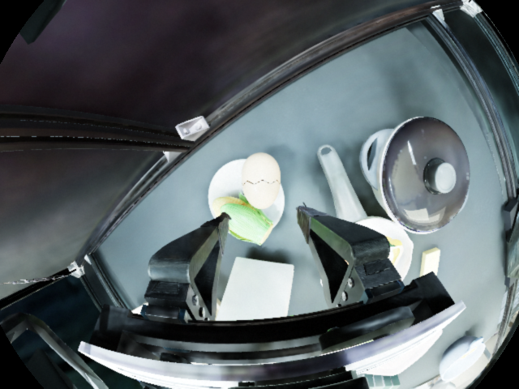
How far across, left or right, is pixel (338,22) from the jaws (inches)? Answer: About 3.7 inches to the right, I think.
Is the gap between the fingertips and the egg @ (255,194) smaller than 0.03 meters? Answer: No
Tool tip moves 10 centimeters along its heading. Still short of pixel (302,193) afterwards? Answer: No
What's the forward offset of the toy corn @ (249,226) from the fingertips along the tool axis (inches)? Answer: Approximately 1.6 inches.
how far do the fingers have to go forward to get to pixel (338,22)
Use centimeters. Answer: Approximately 11.2 centimeters.
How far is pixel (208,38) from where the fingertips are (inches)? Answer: Distance is 5.6 inches.
